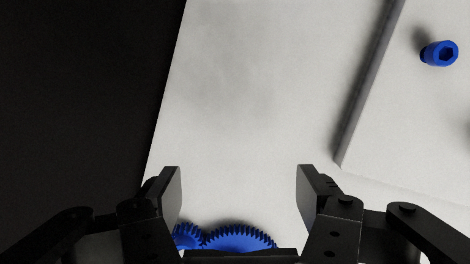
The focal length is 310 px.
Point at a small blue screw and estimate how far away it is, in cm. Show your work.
Location: (443, 57)
Endpoints: (439, 41), (439, 66)
Size in pixels = 66 - 41 = 25 px
True size ≈ 1.2 cm
Distance from the camera = focal length · true size / size in pixels = 310 · 1.2 / 25 = 14.9 cm
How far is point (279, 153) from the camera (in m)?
0.196
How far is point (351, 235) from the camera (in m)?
0.080
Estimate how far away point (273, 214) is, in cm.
20.5
